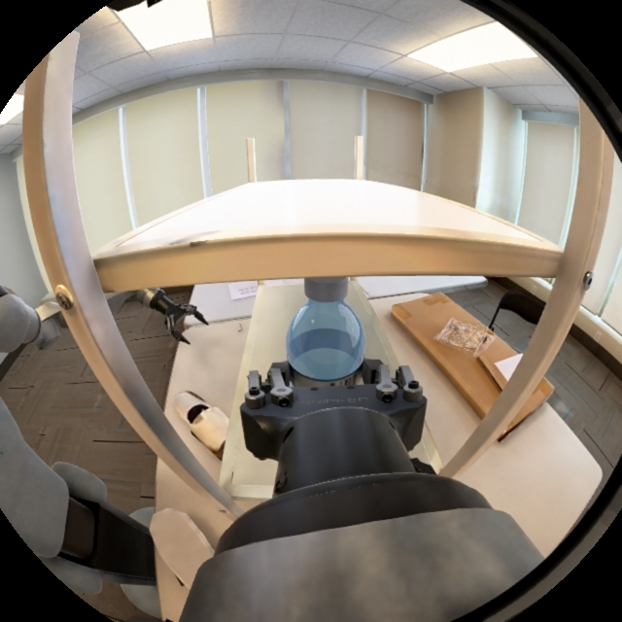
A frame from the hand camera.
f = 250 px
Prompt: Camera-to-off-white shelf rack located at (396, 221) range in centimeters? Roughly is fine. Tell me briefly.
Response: It's 10 centimetres away.

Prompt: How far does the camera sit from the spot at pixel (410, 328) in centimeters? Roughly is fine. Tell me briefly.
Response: About 95 centimetres from the camera.

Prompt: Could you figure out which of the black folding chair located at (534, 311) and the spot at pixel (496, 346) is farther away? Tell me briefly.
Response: Farther: the black folding chair located at (534, 311)

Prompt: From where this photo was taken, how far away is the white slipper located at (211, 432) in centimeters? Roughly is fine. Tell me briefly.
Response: It's 55 centimetres away.

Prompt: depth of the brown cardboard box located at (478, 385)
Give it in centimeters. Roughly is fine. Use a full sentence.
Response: The brown cardboard box located at (478, 385) sits about 65 centimetres away.

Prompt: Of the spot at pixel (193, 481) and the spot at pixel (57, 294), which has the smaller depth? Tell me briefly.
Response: The spot at pixel (57, 294) is closest.

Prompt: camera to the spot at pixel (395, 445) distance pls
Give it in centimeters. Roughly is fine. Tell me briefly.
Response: It's 7 centimetres away.

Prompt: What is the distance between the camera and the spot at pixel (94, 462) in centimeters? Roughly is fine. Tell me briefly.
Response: Its depth is about 102 centimetres.

